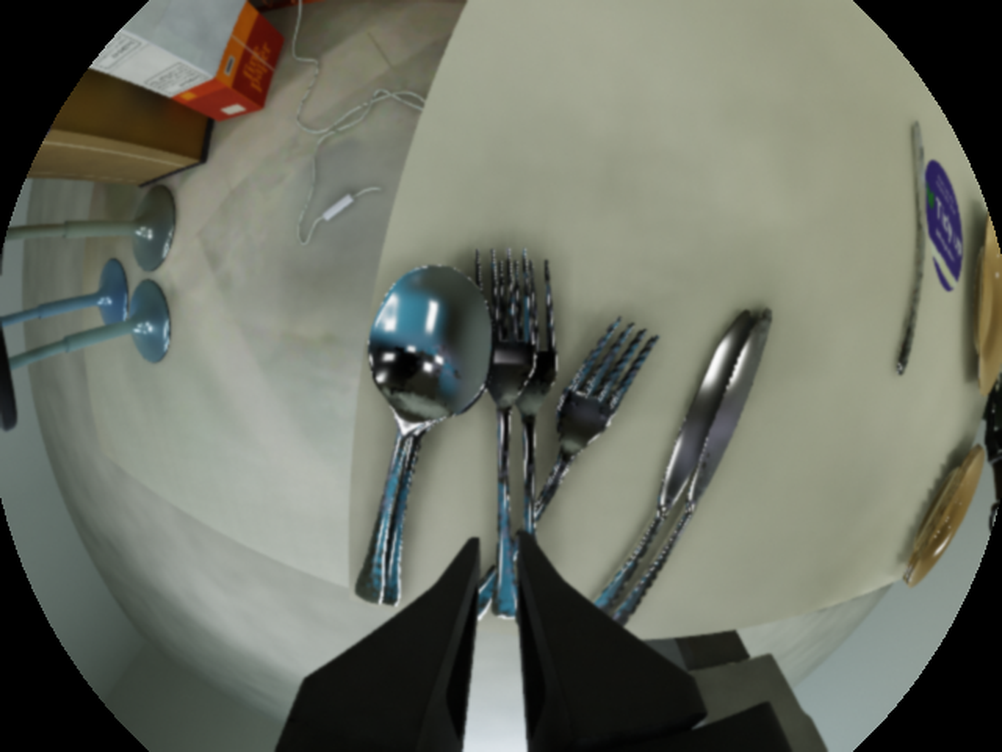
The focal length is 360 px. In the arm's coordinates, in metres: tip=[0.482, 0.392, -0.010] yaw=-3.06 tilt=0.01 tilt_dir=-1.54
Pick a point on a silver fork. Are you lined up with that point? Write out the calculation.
Silver fork: at (578, 414)
Spot straight below the gripper: (500, 480)
Gap right in the picture: about 0.032 m
Gap up in the picture: about 0.027 m
Picture right, in the arm's axes = (cos(yaw), sin(yaw)) = (cos(-3.06), sin(-3.06)) = (-0.997, -0.082)
Picture up, in the arm's axes = (-sin(yaw), cos(yaw)) = (0.082, -0.997)
Move = gap right * picture right + gap up * picture up = 0.032 * (-0.997, -0.082) + 0.027 * (0.082, -0.997) = (-0.030, -0.030) m
Target = tip + move = (0.482, 0.392) + (-0.030, -0.030) = (0.452, 0.362) m
Length of the move = sqrt((-0.030)^2 + (-0.030)^2) = 0.042 m
Lined up (within 0.02 m)? 0.042 >= 0.02, so no
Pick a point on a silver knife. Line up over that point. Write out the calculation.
Silver knife: at (705, 470)
Spot straight below the gripper: (500, 480)
Gap right in the picture: about 0.104 m
Gap up in the picture: about -0.004 m
Picture right, in the arm's axes = (cos(yaw), sin(yaw)) = (cos(-3.06), sin(-3.06)) = (-0.997, -0.082)
Picture up, in the arm's axes = (-sin(yaw), cos(yaw)) = (0.082, -0.997)
Move = gap right * picture right + gap up * picture up = 0.104 * (-0.997, -0.082) + (-0.004) * (0.082, -0.997) = (-0.104, -0.005) m
Target = tip + move = (0.482, 0.392) + (-0.104, -0.005) = (0.378, 0.387) m
Length of the move = sqrt((-0.104)^2 + (-0.005)^2) = 0.104 m
Lined up before moving (within 0.02 m)? 0.104 >= 0.02, so no
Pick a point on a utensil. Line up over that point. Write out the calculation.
Utensil: at (395, 538)
Spot straight below the gripper: (500, 480)
Gap right in the picture: about -0.051 m
Gap up in the picture: about -0.040 m
Picture right, in the arm's axes = (cos(yaw), sin(yaw)) = (cos(-3.06), sin(-3.06)) = (-0.997, -0.082)
Picture up, in the arm's axes = (-sin(yaw), cos(yaw)) = (0.082, -0.997)
Move = gap right * picture right + gap up * picture up = -0.051 * (-0.997, -0.082) + (-0.040) * (0.082, -0.997) = (0.048, 0.044) m
Target = tip + move = (0.482, 0.392) + (0.048, 0.044) = (0.530, 0.436) m
Length of the move = sqrt(0.048^2 + 0.044^2) = 0.065 m
Lined up before moving (within 0.02 m)? 0.065 >= 0.02, so no
